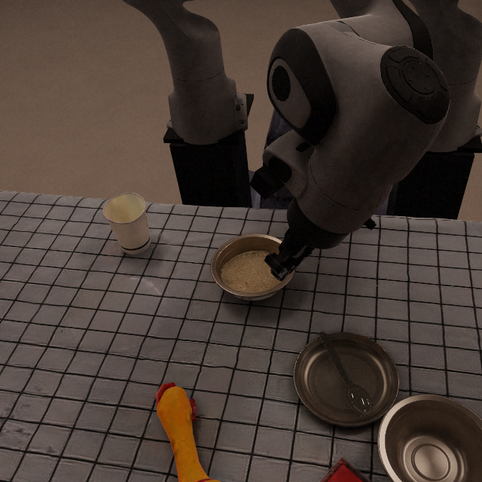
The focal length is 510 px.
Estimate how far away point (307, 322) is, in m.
0.760
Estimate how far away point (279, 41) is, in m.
0.484
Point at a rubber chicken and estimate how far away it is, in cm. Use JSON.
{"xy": [171, 398], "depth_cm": 64.0}
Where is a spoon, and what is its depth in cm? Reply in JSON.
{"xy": [365, 407], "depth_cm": 65.5}
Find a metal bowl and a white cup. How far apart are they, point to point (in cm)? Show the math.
Metal bowl: pixel (238, 242), depth ≈ 83.4 cm
White cup: pixel (126, 205), depth ≈ 88.6 cm
Difference across the image ≈ 20.5 cm
Depth difference = 88.6 − 83.4 = 5.2 cm
Total distance = √(difference across the image² + depth difference²) = √(20.5² + 5.2²) = 21.1 cm
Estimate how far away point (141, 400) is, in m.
0.688
